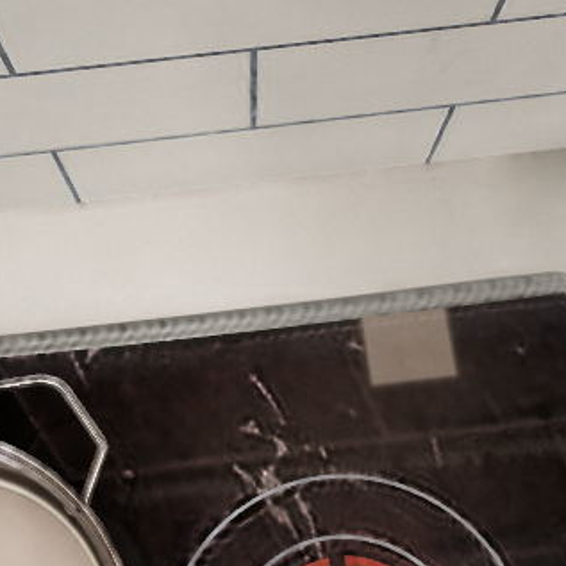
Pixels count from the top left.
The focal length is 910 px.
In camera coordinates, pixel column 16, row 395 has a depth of 24 centimetres.
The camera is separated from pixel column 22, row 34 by 17 centimetres.
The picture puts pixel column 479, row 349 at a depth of 24 centimetres.
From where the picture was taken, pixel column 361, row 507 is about 23 centimetres away.
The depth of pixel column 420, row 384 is 24 centimetres.
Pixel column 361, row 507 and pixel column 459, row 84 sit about 11 centimetres from each other.
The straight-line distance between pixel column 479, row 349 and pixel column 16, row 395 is 12 centimetres.
